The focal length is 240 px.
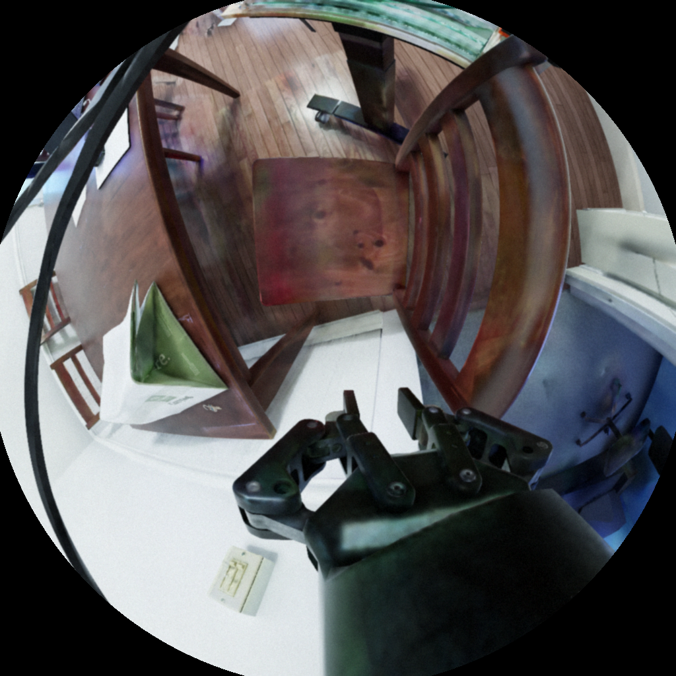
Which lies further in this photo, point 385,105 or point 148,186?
point 385,105

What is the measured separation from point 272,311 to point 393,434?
1.001 meters

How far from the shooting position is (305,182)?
578mm

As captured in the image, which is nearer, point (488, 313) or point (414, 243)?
point (488, 313)

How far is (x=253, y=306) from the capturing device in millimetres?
1293

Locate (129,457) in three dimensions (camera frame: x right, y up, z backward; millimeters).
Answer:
(-888, -511, -666)

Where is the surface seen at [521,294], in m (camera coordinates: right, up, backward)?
(0.173, 0.041, -0.179)

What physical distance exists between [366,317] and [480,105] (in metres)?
1.246

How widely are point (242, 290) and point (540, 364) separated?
1805 mm

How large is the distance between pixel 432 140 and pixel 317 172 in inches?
15.16

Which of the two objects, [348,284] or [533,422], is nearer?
[348,284]

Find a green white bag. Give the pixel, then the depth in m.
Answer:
(164, 373), 0.467 m

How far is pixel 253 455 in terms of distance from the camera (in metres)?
0.549

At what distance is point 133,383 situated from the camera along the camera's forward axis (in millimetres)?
326

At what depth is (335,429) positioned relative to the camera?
11.8 centimetres

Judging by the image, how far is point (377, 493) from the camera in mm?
63

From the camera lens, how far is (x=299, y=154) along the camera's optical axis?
0.892m

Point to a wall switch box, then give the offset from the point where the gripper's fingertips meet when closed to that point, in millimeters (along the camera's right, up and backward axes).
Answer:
(251, 586), offset (-156, -329, -40)

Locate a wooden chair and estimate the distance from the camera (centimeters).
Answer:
(86,415), 75.6 centimeters

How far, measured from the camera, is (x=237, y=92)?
721 mm
